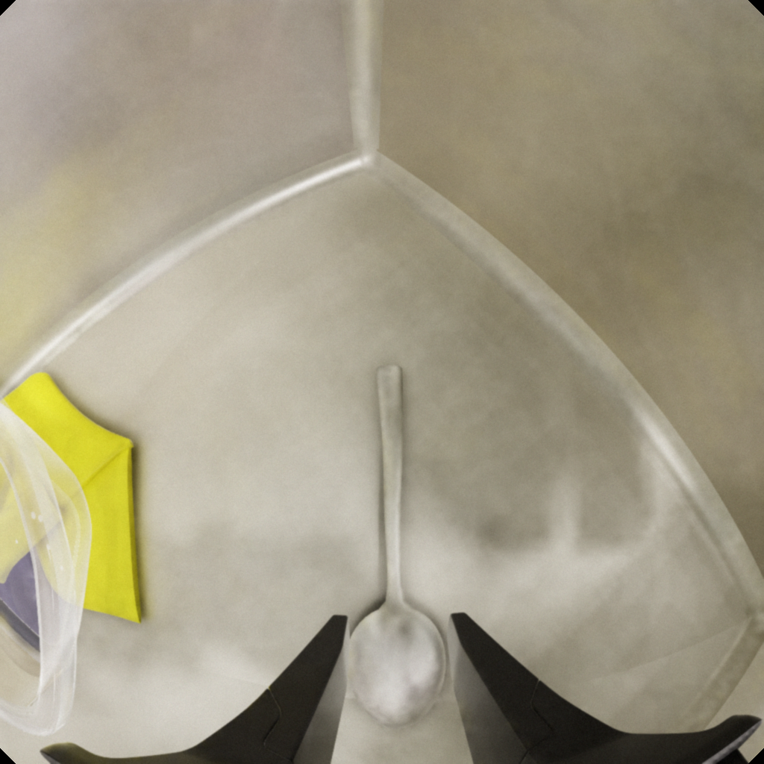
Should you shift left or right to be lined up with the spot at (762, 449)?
right
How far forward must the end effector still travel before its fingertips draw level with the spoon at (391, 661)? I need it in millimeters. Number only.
17
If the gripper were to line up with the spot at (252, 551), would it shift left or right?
left
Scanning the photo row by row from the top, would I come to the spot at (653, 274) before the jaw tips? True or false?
True
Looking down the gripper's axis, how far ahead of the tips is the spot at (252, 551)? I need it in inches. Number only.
1.9
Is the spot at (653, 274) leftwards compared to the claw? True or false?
False
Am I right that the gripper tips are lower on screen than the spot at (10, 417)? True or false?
True
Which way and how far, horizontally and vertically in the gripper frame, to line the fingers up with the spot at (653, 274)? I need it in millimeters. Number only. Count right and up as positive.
(100, 106)
